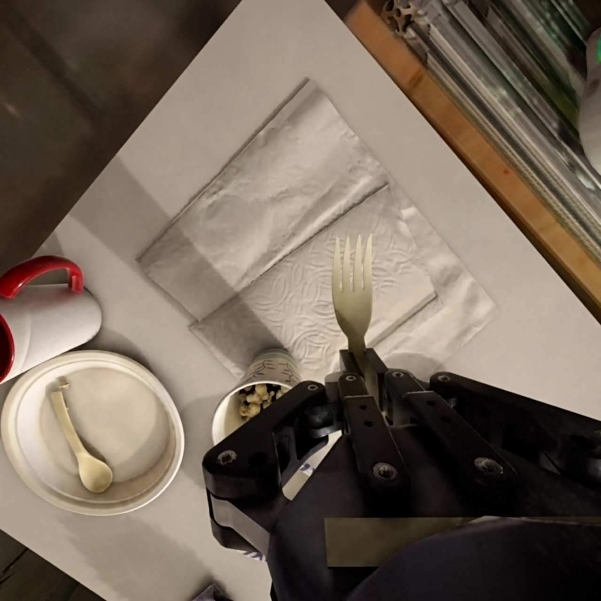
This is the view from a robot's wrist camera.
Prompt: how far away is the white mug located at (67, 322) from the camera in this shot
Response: About 0.263m

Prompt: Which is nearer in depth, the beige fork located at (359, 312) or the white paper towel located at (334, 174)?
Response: The beige fork

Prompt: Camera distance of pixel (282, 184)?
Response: About 0.293m

